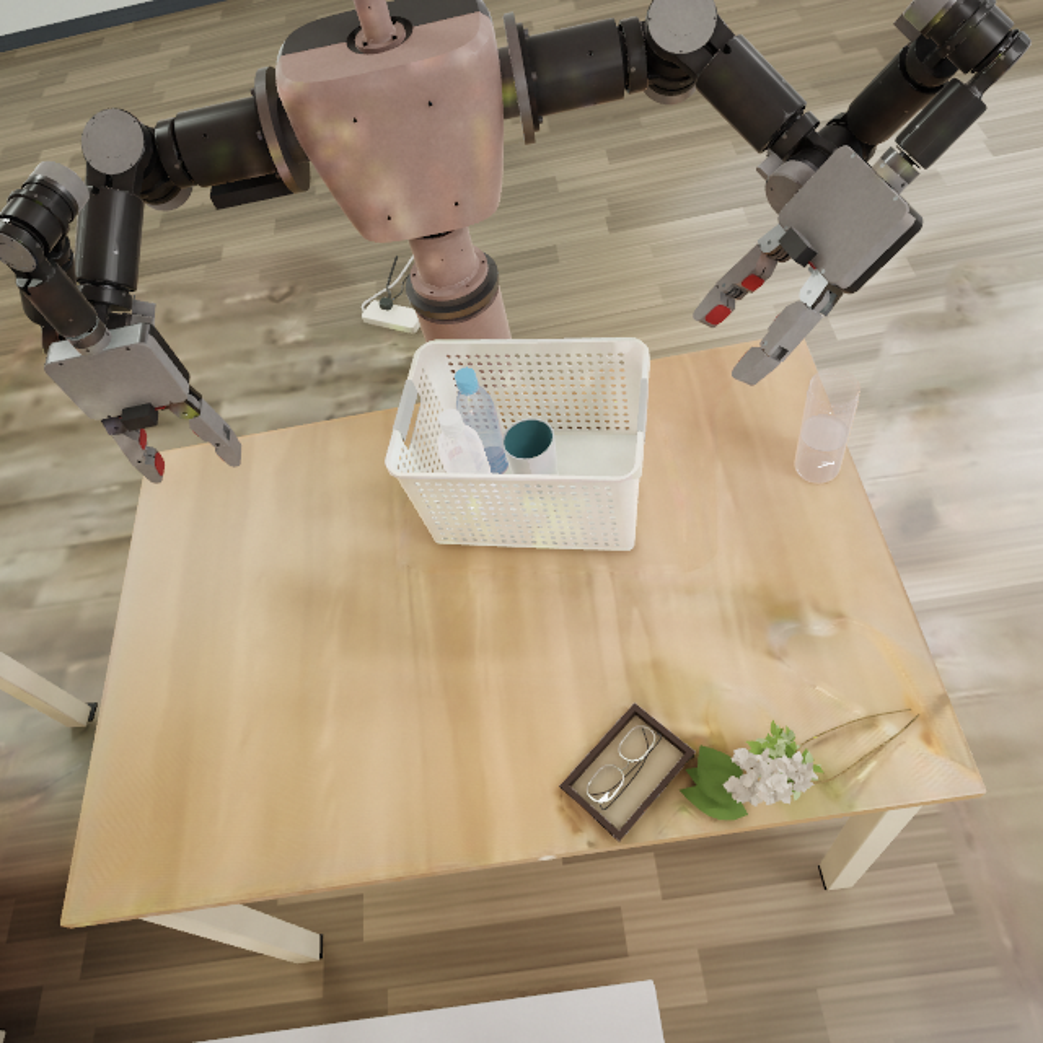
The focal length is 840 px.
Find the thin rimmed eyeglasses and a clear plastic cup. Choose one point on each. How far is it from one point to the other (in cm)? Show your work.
Thin rimmed eyeglasses: at (602, 783), depth ≈ 107.5 cm
Clear plastic cup: at (831, 432), depth ≈ 118.0 cm
Difference in the image plane ≈ 56.5 cm
Depth difference = 118.0 − 107.5 = 10.5 cm
Total distance = √(difference in the image plane² + depth difference²) = √(56.5² + 10.5²) = 57.5 cm
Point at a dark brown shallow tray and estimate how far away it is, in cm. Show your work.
Location: (672, 748)
Edges: (588, 814), (664, 727)
Size in the image = √((664 − 588)² + (814 − 727)²) = 116 px
Real size ≈ 14.9 cm
Distance = focal length × real size / size in the image = 840 × 14.9 / 116 = 107.9 cm
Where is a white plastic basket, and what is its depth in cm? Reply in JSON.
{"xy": [592, 468], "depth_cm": 136.7}
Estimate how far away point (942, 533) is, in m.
2.02
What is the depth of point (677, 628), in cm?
119.8
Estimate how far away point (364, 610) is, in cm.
129.7
